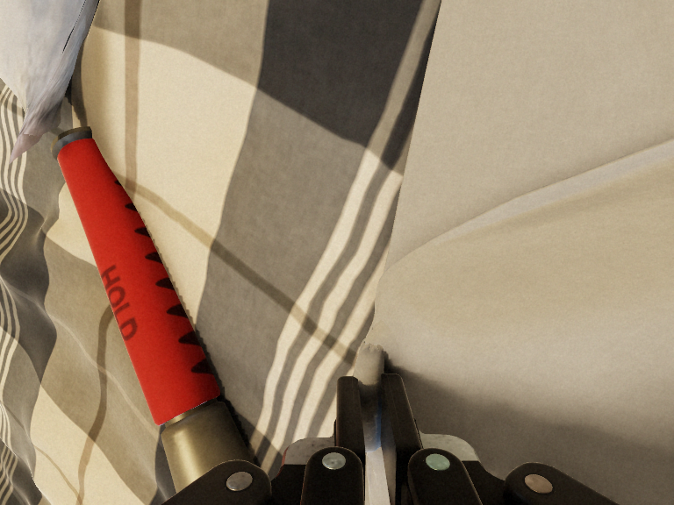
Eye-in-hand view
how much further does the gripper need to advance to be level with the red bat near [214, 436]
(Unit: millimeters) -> Around 67 mm
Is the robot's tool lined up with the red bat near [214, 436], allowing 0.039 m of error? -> No
